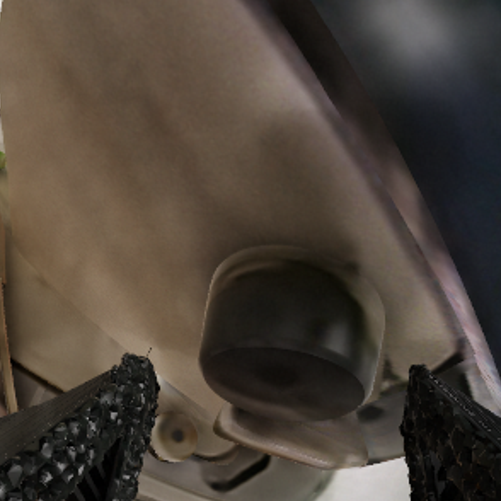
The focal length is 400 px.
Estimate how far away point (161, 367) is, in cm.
17.0
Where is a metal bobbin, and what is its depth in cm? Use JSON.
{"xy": [174, 433], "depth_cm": 15.6}
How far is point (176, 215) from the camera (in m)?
0.109
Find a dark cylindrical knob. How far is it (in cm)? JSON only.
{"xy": [278, 339], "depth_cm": 8.7}
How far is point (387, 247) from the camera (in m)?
0.099
